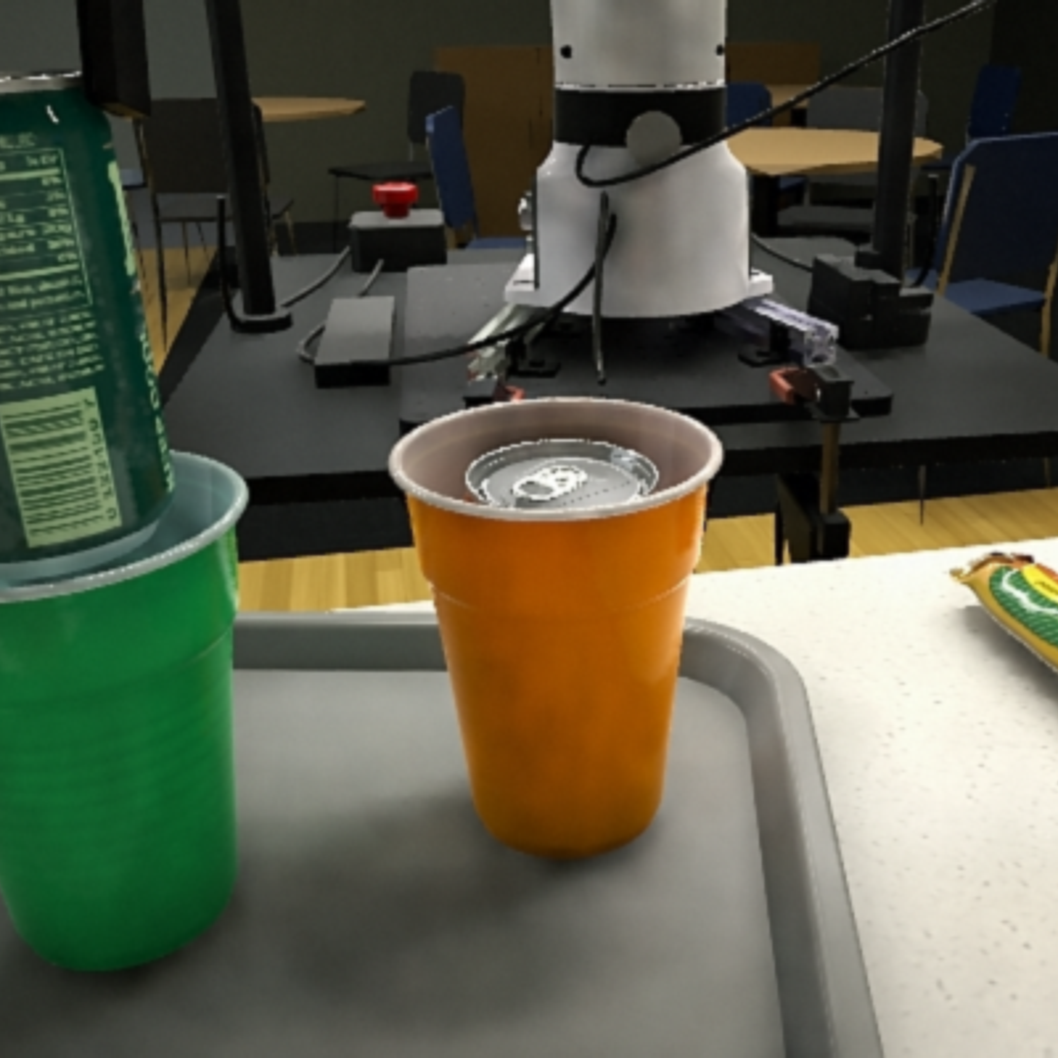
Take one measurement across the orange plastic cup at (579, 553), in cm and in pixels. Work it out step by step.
Real size ≈ 13.3 cm
Opposite edges: (540, 399), (648, 825)
Apparent size = √((648 - 540)² + (825 - 399)²) = 439 px
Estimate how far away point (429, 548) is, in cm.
32.7
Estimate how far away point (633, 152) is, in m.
0.77
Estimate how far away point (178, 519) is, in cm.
34.5
